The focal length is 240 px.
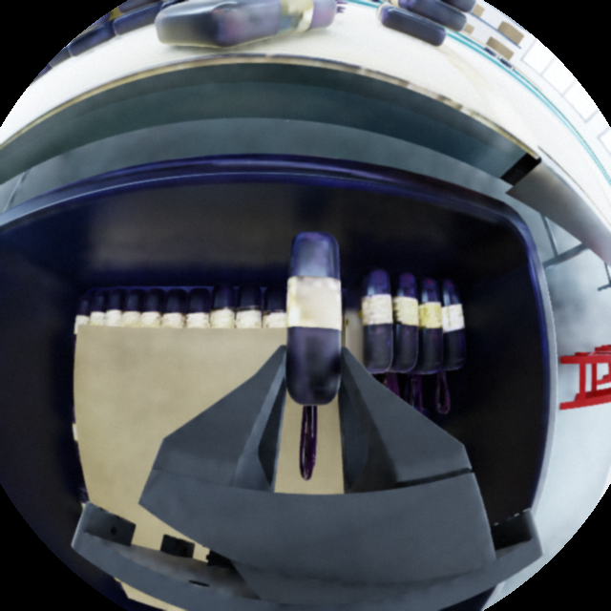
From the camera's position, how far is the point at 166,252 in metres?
0.172

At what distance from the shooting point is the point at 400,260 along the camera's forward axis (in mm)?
198

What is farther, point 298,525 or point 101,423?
point 101,423

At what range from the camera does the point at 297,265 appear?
0.368 ft

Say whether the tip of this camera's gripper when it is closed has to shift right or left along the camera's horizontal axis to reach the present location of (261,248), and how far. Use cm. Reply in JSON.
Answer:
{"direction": "left", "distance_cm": 3.7}

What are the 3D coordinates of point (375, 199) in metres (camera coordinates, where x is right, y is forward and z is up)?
(0.038, 0.120, 0.058)

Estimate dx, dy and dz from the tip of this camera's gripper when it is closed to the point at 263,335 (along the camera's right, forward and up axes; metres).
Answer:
(-0.043, 0.108, -0.004)

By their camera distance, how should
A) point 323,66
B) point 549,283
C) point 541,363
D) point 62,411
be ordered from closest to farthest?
point 323,66 < point 541,363 < point 62,411 < point 549,283

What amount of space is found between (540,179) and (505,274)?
0.261 ft

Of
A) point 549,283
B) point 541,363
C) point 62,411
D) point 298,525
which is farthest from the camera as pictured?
point 549,283

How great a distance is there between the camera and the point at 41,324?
0.156m

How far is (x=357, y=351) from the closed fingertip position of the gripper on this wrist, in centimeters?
8.4

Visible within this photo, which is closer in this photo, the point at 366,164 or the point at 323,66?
the point at 323,66

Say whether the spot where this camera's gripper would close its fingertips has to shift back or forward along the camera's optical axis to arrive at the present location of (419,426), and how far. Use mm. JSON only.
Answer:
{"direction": "back", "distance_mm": 65}

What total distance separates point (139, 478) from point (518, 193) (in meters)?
0.421

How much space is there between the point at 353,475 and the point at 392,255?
0.164m

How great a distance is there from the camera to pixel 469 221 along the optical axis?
0.432 feet

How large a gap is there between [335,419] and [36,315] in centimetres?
34.3

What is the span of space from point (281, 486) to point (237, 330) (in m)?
0.160

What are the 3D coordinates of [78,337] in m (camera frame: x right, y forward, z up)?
(-0.263, 0.194, -0.037)

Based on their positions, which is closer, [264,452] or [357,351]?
[264,452]

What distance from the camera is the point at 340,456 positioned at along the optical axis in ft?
0.671

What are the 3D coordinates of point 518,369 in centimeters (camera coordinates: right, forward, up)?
(15.7, 12.6, -4.7)

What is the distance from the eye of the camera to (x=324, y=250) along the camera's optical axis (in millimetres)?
113

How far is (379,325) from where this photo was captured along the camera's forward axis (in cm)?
17.6

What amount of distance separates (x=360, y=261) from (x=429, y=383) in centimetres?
16.5

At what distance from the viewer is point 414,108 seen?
0.086m
